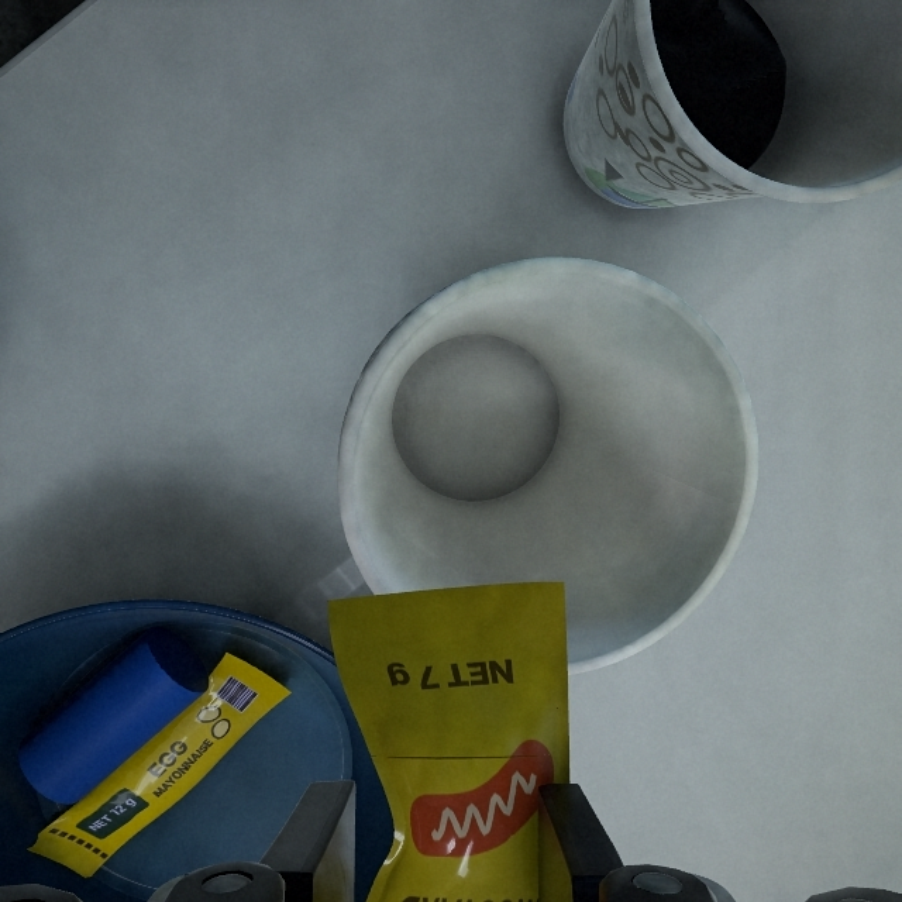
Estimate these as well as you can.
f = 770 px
How wide must the gripper open to fit around the blue cylinder @ (168,667), in centimeters?
roughly 2.9 cm
At what distance from the camera does the blue cylinder @ (168,667) appear, in centimeters?
roughly 26.2 cm
Estimate the distance between the camera and the mustard packet @ (437,725). Use centimeters.
roughly 11.7 cm
I want to know how far the blue cylinder @ (168,667) is from the mustard packet @ (437,725). Use centimeters.
roughly 17.5 cm
please estimate depth for the paper cup @ (543,396)
Use centimeters.
roughly 26.8 cm
